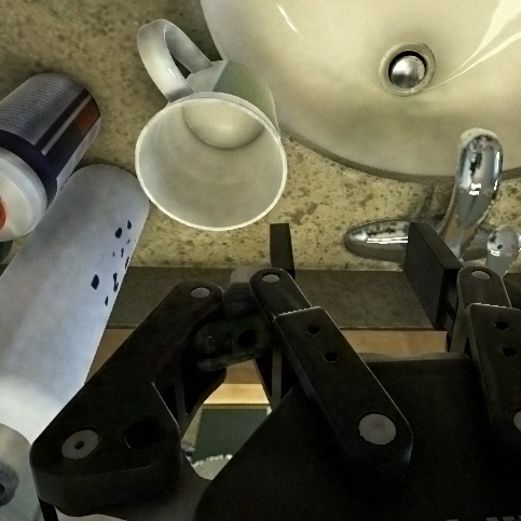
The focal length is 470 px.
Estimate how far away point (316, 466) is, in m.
0.077
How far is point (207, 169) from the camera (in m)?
0.360
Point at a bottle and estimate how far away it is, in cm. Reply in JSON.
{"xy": [44, 129], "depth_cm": 29.8}
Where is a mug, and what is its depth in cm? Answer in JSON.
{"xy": [211, 176], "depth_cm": 35.6}
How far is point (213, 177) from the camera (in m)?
0.355
